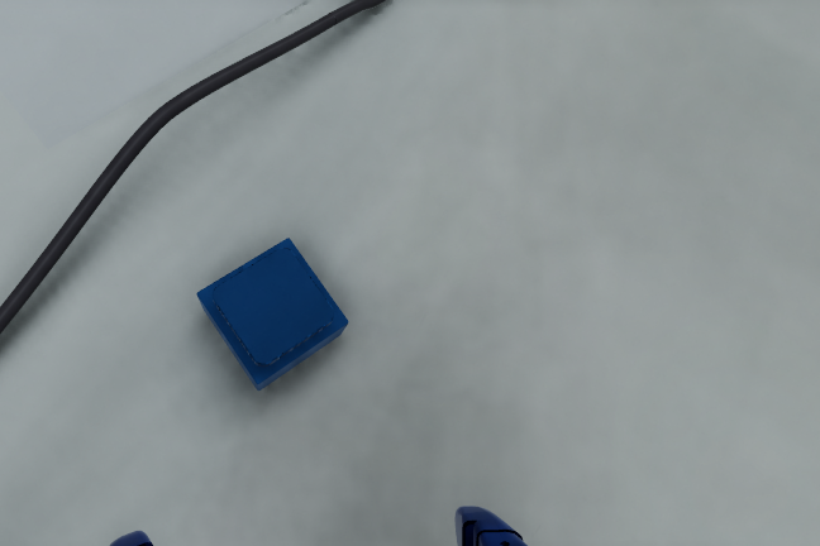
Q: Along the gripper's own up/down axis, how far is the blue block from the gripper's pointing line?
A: up by 2.9 cm
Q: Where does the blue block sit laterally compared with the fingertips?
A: left by 3.3 cm
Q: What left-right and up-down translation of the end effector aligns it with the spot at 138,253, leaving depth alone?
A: left by 7.8 cm; up by 4.0 cm
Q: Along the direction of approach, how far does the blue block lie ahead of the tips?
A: 5.0 cm
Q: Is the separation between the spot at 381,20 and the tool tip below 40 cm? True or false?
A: true
